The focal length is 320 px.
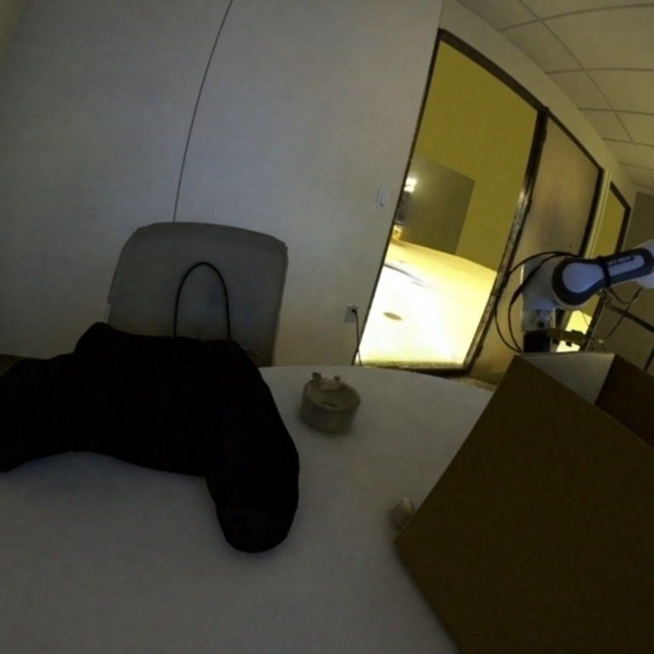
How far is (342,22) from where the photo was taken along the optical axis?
118.9 centimetres

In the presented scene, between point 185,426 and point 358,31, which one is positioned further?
point 358,31

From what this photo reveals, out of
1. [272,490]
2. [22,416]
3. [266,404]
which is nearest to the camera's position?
[22,416]

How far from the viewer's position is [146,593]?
194 millimetres

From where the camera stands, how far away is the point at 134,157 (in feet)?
3.942

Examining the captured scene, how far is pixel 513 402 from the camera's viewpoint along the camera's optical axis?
0.222 m

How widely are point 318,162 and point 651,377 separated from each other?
161.2cm

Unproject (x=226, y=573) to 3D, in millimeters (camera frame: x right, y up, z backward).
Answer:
(-99, -243, -245)

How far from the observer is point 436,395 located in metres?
0.689

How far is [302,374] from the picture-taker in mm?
649

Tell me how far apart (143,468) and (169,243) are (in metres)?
0.497

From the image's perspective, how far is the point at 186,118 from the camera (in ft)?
3.966

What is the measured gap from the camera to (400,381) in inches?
28.24

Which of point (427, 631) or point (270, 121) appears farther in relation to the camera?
point (270, 121)

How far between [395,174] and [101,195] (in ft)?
5.137

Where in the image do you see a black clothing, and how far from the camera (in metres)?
[62,404], 0.228 metres

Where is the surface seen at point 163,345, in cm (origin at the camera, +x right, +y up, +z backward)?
(-24.0, -2.7, -43.4)

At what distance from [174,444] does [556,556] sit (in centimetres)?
37.6
